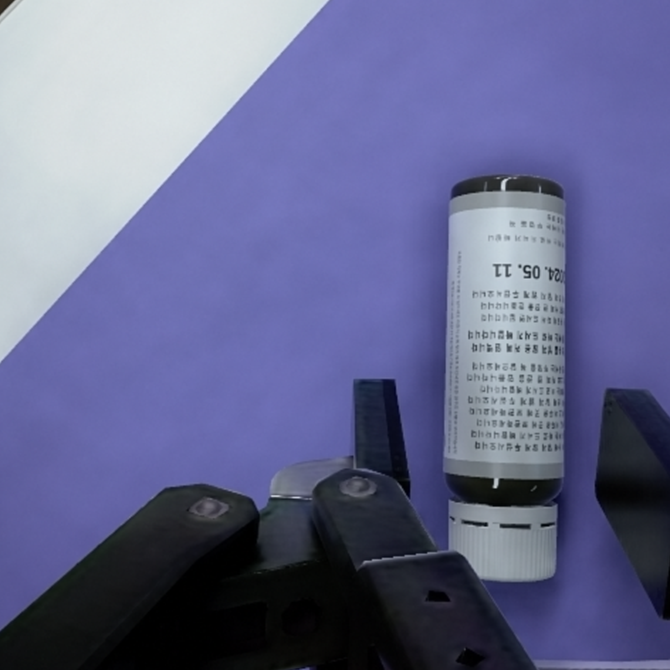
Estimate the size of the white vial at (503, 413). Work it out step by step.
Actual size ≈ 7.8 cm
Edge pixels: (501, 581), (508, 174)
Size in pixels = √((508 − 501)² + (581 − 174)²) = 407 px
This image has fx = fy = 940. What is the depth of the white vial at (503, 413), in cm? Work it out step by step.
Depth = focal length × actual size / size in pixels = 940 × 7.8 / 407 = 18.0 cm
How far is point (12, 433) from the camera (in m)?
0.199
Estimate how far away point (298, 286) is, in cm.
20.5
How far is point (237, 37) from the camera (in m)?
0.214
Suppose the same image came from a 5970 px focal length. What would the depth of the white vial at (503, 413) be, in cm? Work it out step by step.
Depth = focal length × actual size / size in pixels = 5970 × 7.8 / 407 = 114.4 cm
